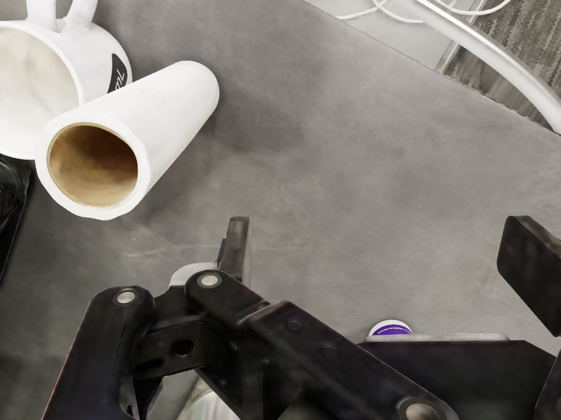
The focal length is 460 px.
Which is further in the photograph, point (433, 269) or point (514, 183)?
point (433, 269)

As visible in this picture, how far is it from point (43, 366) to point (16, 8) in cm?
37.4

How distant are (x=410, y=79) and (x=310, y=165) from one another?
11.3 centimetres

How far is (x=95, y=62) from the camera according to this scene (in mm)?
318

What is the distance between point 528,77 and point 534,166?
0.103m

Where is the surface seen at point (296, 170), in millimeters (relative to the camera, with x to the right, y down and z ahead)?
(14, -36, 423)

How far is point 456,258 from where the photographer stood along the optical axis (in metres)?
0.459

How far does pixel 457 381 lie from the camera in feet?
0.273

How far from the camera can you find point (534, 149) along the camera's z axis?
0.413 meters

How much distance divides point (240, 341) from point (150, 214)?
36.8cm

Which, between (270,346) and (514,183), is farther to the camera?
(514,183)

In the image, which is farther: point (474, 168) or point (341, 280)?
point (341, 280)

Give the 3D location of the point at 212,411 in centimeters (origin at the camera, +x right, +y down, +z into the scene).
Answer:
(-7.0, 20.8, 47.5)

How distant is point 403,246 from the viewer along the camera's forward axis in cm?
45.4

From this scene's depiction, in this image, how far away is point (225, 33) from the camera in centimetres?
37.5

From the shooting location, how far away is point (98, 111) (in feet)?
0.649

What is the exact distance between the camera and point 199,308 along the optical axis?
10.3cm
